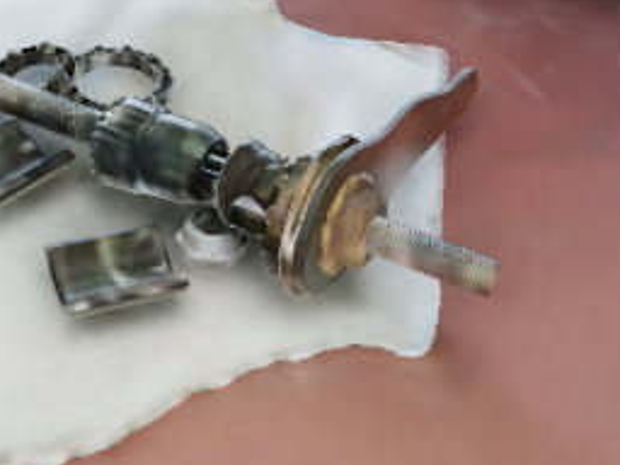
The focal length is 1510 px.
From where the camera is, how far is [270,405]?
35.5 cm

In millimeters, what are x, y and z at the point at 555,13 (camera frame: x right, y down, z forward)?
(80, -71, 483)

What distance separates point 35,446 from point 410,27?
0.641ft

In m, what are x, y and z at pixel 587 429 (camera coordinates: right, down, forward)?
(0.066, 0.047, 0.360)

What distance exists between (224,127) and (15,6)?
0.265 ft

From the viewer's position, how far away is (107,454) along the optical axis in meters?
0.34

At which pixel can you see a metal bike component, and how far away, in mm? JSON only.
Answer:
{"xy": [333, 221], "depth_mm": 356}

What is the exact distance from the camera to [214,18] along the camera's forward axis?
45.8 cm

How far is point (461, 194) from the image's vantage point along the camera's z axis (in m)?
0.41

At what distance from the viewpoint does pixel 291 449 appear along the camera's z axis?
1.138ft

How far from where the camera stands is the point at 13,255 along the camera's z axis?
377mm

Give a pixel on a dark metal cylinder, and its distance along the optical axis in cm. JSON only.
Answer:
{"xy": [168, 146], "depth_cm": 37.5}

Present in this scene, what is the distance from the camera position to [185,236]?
0.38m

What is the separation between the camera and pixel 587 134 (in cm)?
44.0
